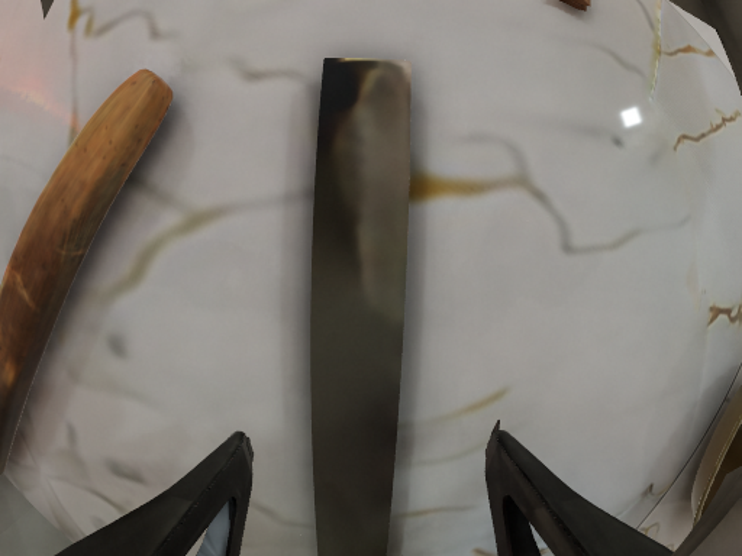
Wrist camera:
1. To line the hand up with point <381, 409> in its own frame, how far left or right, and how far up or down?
right 0.4 centimetres, down 1.5 centimetres
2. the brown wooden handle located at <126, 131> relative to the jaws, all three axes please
left 10.0 centimetres, up 9.3 centimetres, forward 6.1 centimetres
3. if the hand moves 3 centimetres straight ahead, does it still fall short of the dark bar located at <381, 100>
yes
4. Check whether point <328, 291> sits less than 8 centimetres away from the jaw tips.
yes
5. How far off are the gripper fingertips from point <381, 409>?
about 3.6 centimetres
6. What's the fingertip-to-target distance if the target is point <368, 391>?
about 3.6 centimetres
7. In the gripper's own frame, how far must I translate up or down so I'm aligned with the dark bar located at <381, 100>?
up 9.5 centimetres
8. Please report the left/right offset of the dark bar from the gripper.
right 0.4 centimetres
